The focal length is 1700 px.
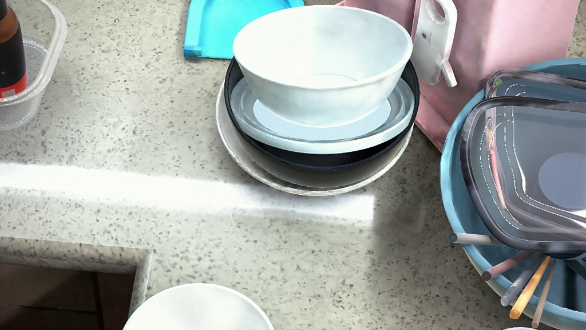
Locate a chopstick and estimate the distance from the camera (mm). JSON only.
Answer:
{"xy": [524, 300], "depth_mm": 1265}

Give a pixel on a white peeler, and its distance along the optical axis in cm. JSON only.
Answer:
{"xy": [435, 43], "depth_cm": 145.4}

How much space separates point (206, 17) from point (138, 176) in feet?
0.62

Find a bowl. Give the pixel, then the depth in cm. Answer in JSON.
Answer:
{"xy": [304, 51], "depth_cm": 152.1}

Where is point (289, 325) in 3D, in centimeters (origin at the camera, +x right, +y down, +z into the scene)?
(-0.3, 13.4, 143.0)

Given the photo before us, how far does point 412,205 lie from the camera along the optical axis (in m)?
1.50

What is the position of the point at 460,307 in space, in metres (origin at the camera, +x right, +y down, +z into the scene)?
(0.142, 0.120, 1.444)

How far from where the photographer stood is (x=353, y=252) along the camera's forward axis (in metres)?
1.47

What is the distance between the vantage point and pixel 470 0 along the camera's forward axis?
1400mm

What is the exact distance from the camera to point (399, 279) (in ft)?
4.78

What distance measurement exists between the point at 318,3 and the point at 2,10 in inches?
12.70

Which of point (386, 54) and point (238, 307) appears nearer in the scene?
point (238, 307)

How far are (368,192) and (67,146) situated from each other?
27.2 centimetres

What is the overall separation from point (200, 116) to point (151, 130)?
46 millimetres

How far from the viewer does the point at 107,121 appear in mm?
1546

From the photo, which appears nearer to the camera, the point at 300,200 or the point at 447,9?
the point at 447,9

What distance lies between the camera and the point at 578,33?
5.311ft

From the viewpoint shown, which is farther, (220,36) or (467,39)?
(220,36)

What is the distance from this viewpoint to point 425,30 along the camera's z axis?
4.775 feet

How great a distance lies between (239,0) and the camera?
162.8 cm
